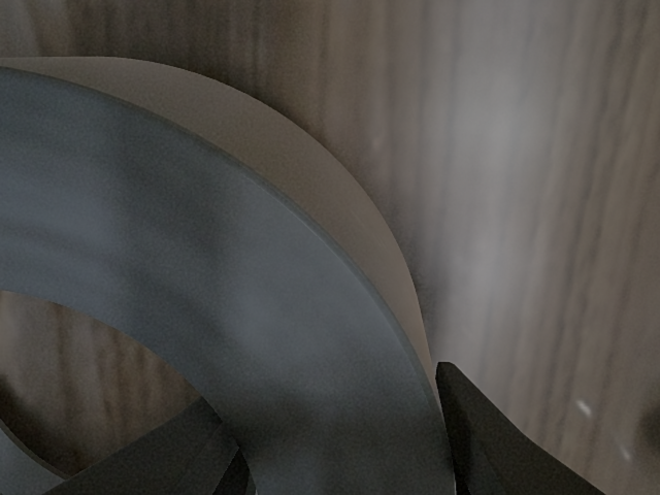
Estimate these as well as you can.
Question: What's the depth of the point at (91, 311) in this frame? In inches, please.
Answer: 3.1 in

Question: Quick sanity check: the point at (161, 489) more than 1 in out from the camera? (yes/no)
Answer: yes

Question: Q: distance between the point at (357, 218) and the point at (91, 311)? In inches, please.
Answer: 1.7 in

